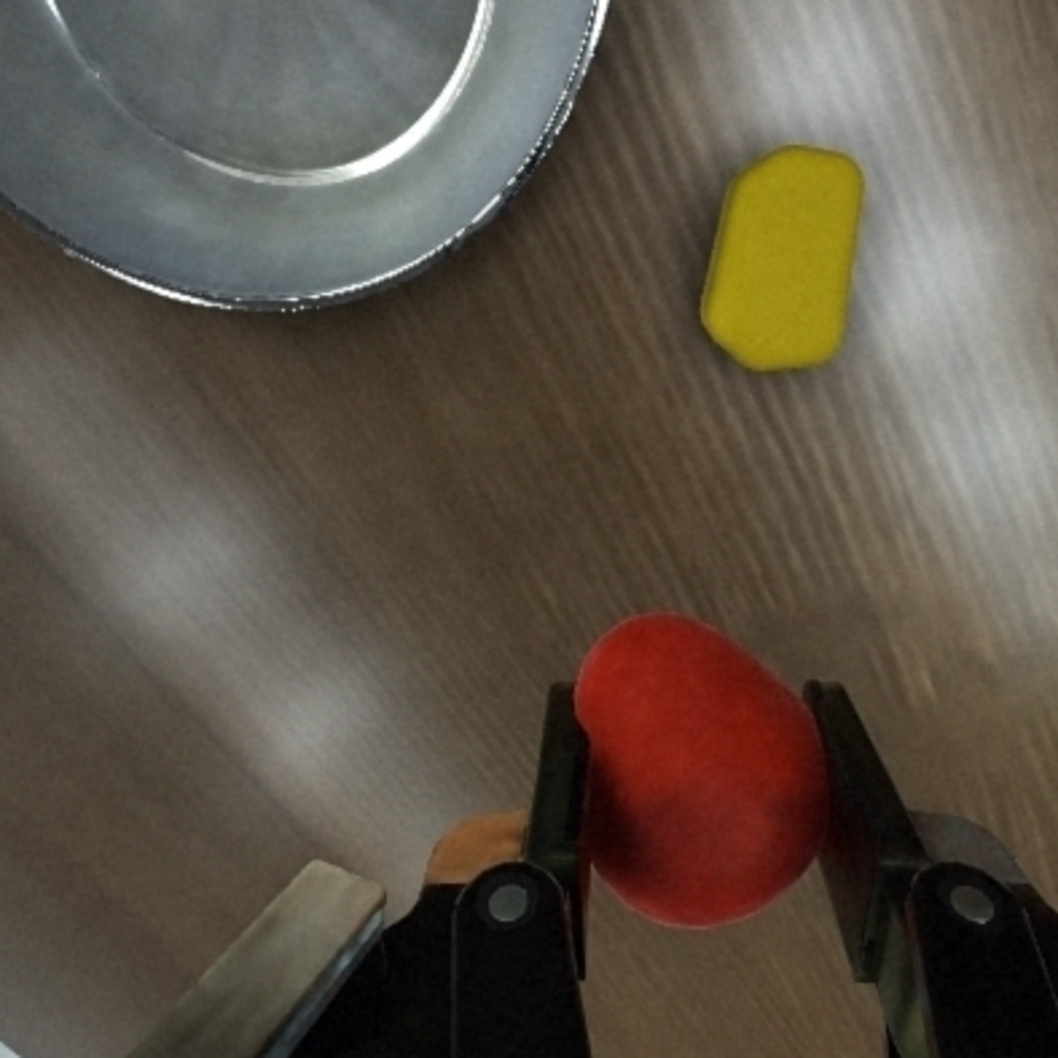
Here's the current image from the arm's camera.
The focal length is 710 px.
Confirm or deny: the red rounded toy at pixel (718, 793) is wider than 8 cm. Answer yes or no. No.
Depth of the red rounded toy at pixel (718, 793) from the viewer in centimetres? Digits only. 9.4
